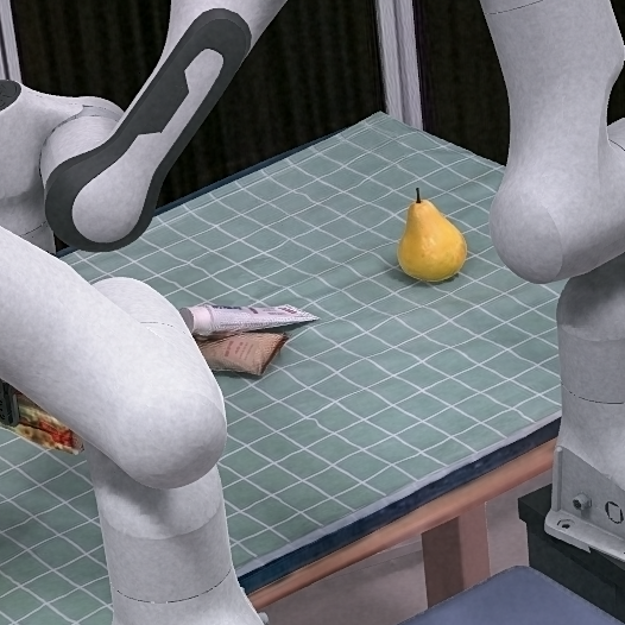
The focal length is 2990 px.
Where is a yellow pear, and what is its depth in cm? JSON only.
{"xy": [427, 246], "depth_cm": 334.0}
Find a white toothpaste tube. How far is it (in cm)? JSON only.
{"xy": [271, 316], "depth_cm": 328.4}
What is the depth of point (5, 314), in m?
2.43
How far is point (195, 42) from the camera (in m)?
2.68
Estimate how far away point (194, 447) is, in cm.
244.6
